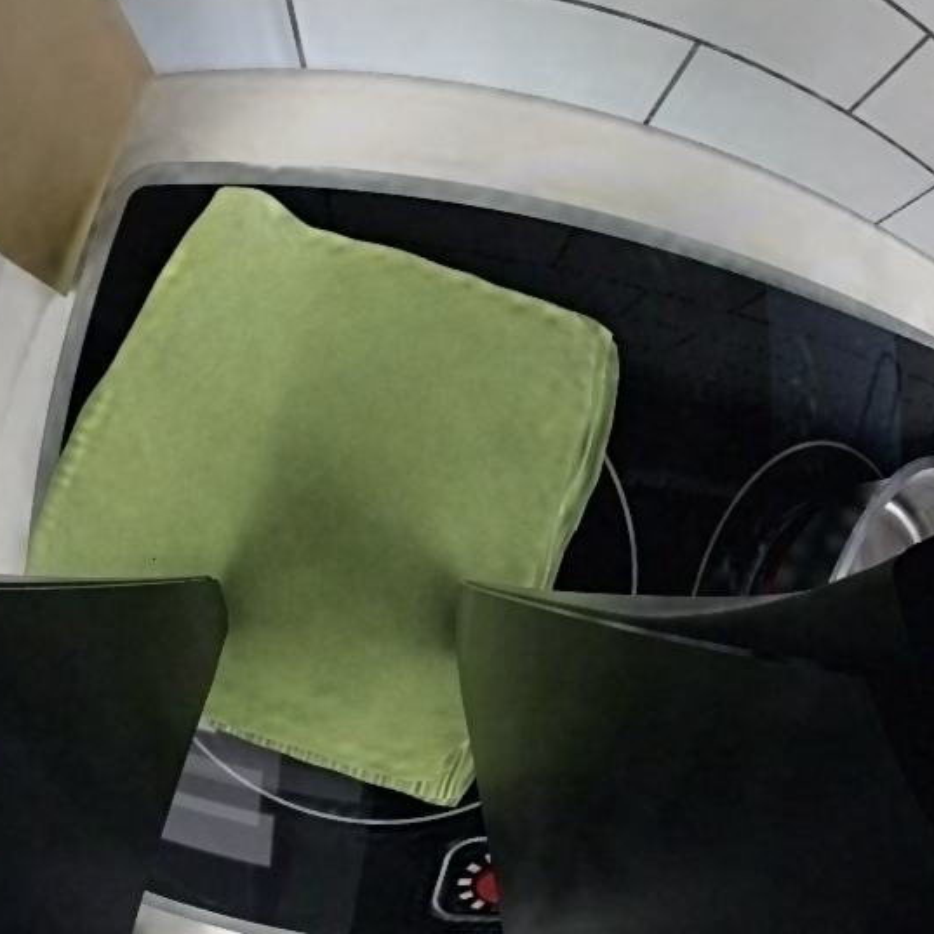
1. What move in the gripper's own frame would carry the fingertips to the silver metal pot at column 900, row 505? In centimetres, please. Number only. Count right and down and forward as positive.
[+15.2, -0.4, +1.2]
